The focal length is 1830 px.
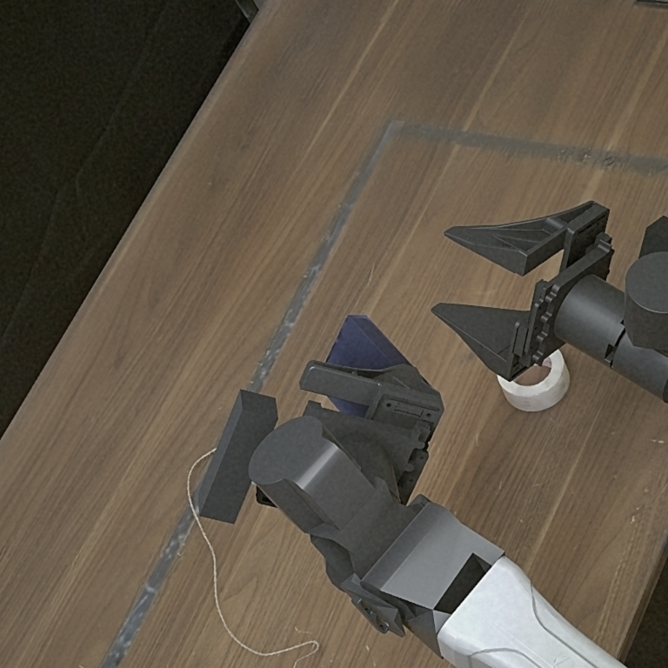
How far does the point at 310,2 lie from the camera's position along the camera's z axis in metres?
2.23

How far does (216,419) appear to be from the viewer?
6.250 feet

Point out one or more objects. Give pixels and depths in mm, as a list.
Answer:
- white tape roll (557, 381): 1763 mm

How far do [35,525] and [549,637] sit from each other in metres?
0.93

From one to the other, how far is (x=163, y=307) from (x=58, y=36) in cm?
31.5

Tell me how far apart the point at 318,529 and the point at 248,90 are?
1107 millimetres

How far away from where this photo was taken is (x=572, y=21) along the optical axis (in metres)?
2.07

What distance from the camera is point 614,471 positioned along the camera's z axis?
1.72 meters

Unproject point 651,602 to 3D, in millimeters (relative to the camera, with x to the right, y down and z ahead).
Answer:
(451, 381, 2596)

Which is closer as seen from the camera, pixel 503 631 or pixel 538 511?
pixel 503 631

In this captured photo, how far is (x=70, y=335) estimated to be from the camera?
2040mm

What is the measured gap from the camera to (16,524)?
75.16 inches

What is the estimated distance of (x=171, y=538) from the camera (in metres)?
1.83

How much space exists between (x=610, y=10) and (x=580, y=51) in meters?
0.07

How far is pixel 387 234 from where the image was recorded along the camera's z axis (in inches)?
77.83

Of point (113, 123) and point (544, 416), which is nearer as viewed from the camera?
point (544, 416)

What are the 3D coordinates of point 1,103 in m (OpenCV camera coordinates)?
(-0.348, -0.241, 1.916)

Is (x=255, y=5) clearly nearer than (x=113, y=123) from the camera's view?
No
